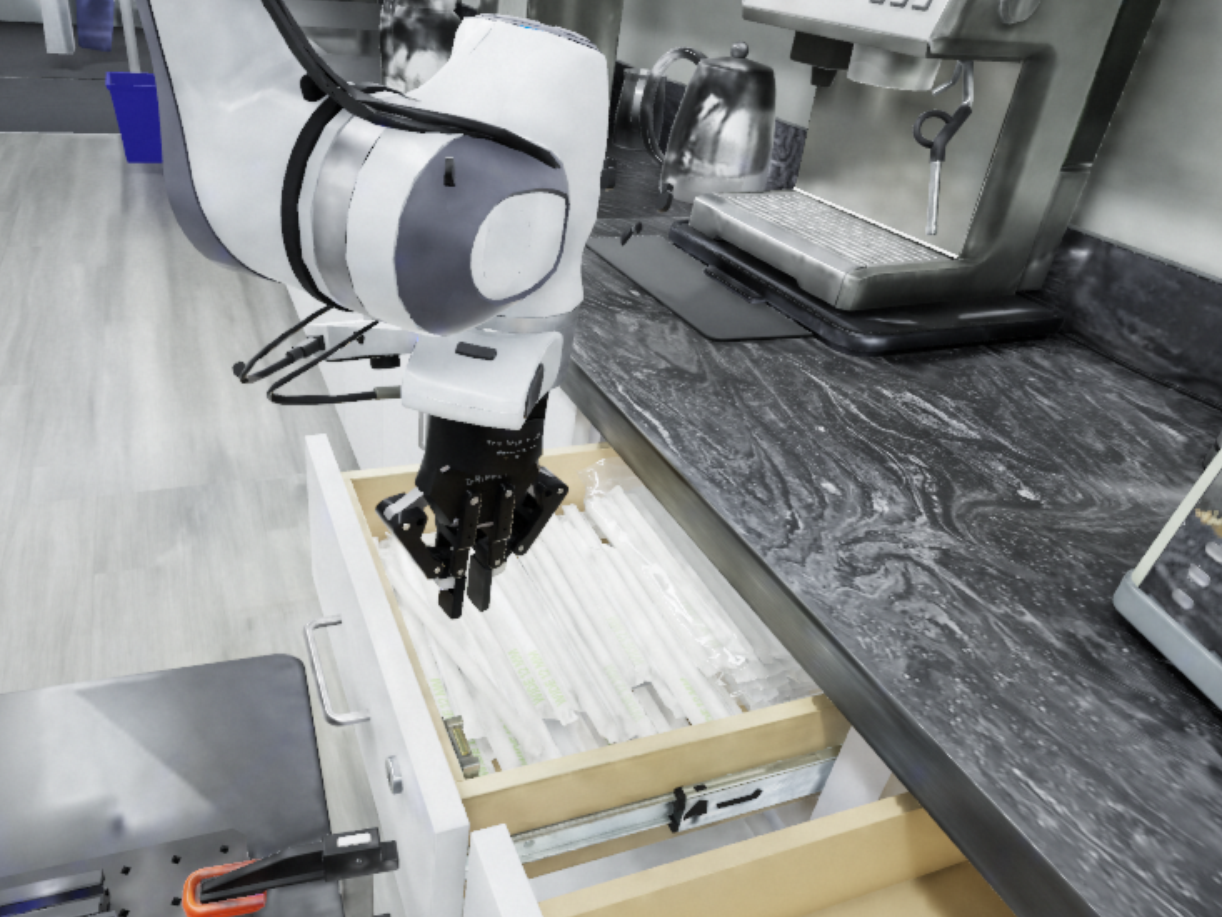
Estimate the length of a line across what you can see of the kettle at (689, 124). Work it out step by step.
Real size ≈ 20.7 cm
Opposite edges: (640, 129), (774, 118)
Size in pixels = √((774 − 640)² + (129 − 118)²) = 134 px
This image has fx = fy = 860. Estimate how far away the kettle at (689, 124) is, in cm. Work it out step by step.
Distance = focal length × real size / size in pixels = 860 × 20.7 / 134 = 132.9 cm
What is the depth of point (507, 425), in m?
0.43
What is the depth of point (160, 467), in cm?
215.5
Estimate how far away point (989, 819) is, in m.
0.42
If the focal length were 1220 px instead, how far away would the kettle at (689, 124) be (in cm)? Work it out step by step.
Distance = focal length × real size / size in pixels = 1220 × 20.7 / 134 = 188.5 cm
